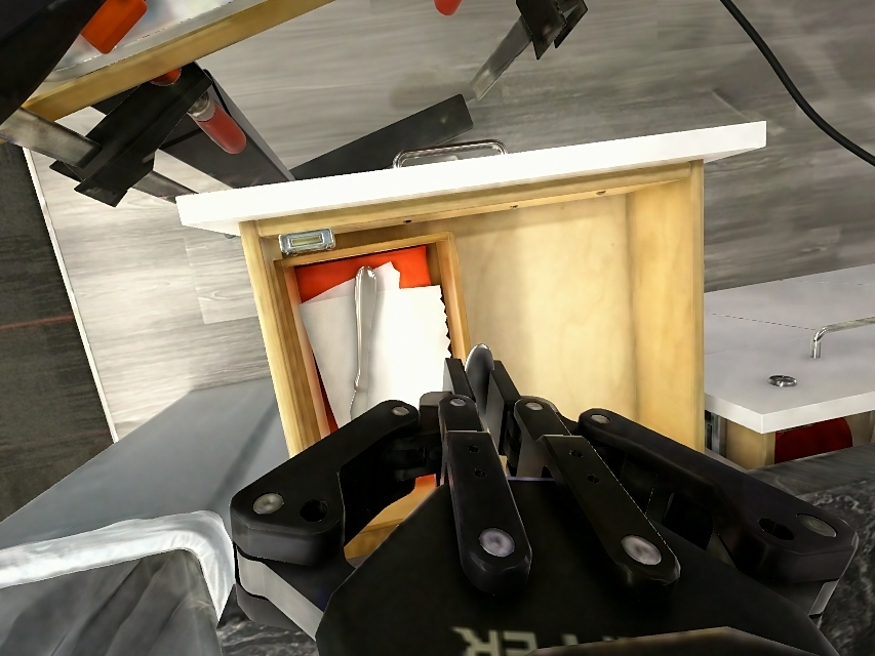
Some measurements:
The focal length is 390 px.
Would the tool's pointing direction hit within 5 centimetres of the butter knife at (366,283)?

No

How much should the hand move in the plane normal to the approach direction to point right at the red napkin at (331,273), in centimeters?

9.9 centimetres to the left / 0.9 centimetres up

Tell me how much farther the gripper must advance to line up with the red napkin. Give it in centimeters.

21.4 centimetres

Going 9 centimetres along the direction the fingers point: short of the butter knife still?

Yes

